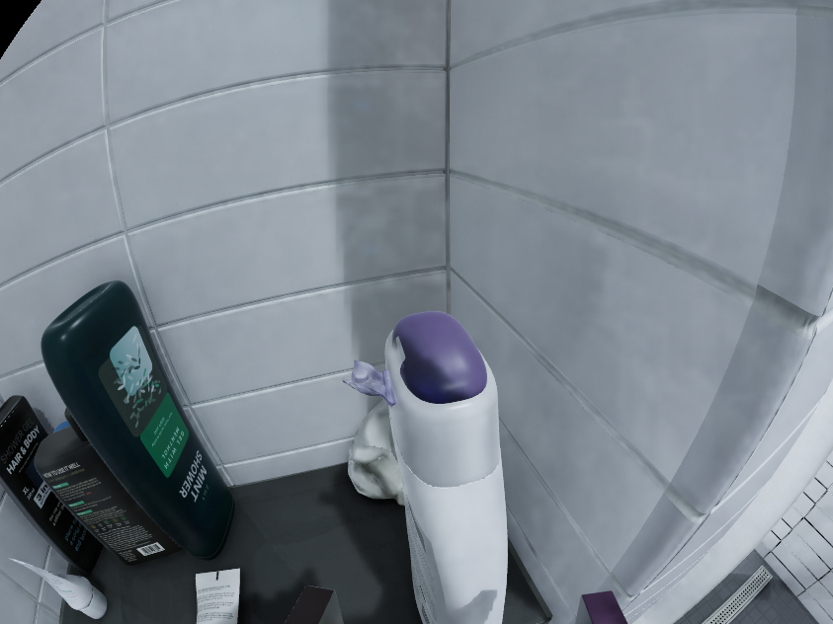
Relative to the gripper, is the tube at pixel (221, 607) on the left?
Options: Yes | No
Yes
Should you shift left or right to be lined up with the tall dark green bottle at pixel (127, 392)?
Options: right | left
left
From the wrist camera, does the surface at (544, 36) show up left or right of the gripper?
Options: left | right
right
how much further does the gripper need to advance to be level with the tall dark green bottle at pixel (127, 392)
Options: 6.0 centimeters | 8.8 centimeters | 13.0 centimeters | 4.0 centimeters
8.8 centimeters
distance camera the tall white bottle at pixel (466, 541)
Options: 15.7 centimeters | 10.7 centimeters
10.7 centimeters
Shift needed to aim at the surface at (524, 383), excluding any forward motion?
Options: right 3.1 centimeters, down 3.3 centimeters | left 3.1 centimeters, down 3.3 centimeters | right 3.1 centimeters, up 3.3 centimeters | left 3.1 centimeters, up 3.3 centimeters
right 3.1 centimeters, up 3.3 centimeters
What forward advance puts the fingertips level with the tube at pixel (221, 607)?
Options: 10.2 centimeters | 21.6 centimeters
10.2 centimeters
Do you know how far the fingertips are from the surface at (432, 328)?
Options: 7.8 centimeters | 13.5 centimeters
7.8 centimeters
